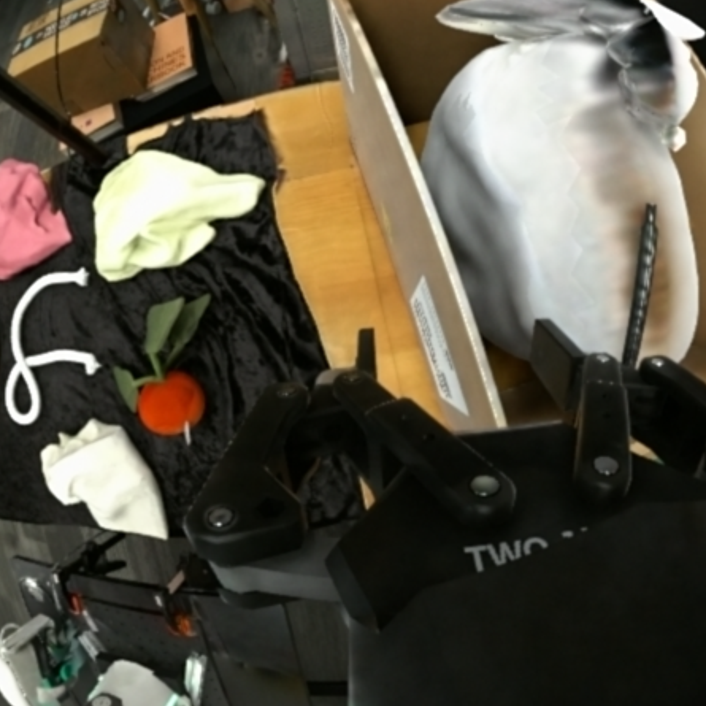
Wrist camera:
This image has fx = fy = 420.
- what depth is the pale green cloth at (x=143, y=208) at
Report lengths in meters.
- approx. 0.477 m
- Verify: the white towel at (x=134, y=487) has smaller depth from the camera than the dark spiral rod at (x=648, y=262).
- no
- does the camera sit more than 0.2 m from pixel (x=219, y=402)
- yes
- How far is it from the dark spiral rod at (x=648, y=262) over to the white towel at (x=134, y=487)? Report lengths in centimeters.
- approx. 59.2 cm
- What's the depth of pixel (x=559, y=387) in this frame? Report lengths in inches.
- approx. 5.4 in
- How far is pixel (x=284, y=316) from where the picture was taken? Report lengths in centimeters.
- approx. 51.7 cm
